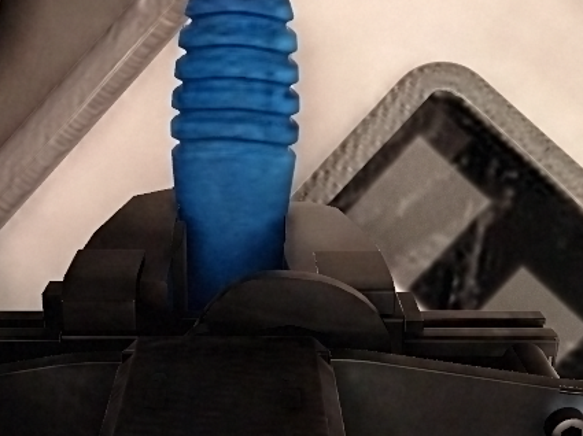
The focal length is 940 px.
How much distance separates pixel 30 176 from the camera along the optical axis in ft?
0.762

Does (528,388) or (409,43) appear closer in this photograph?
(528,388)

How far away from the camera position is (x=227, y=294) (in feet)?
0.424

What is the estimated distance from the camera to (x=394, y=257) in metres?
0.230

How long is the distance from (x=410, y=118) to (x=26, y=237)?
10.2 centimetres

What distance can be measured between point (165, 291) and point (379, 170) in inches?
3.92

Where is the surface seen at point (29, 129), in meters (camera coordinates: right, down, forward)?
(-0.065, -0.022, 0.231)

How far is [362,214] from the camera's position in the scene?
0.755 feet

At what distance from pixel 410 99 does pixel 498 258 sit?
4.4 centimetres

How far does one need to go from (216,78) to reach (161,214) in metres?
0.026

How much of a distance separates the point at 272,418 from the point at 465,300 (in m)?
0.131

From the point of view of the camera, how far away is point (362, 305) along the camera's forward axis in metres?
0.130

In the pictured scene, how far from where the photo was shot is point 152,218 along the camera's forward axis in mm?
164

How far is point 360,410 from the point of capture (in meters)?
0.126

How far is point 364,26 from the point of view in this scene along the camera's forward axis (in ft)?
0.765

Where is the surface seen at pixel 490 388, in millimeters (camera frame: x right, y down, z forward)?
(26, 23, 126)

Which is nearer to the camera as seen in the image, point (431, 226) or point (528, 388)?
point (528, 388)

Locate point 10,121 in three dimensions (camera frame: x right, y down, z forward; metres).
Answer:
(-0.089, -0.031, 0.293)

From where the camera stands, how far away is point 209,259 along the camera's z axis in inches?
6.79

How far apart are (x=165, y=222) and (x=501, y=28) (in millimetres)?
111

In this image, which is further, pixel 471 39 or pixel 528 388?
pixel 471 39
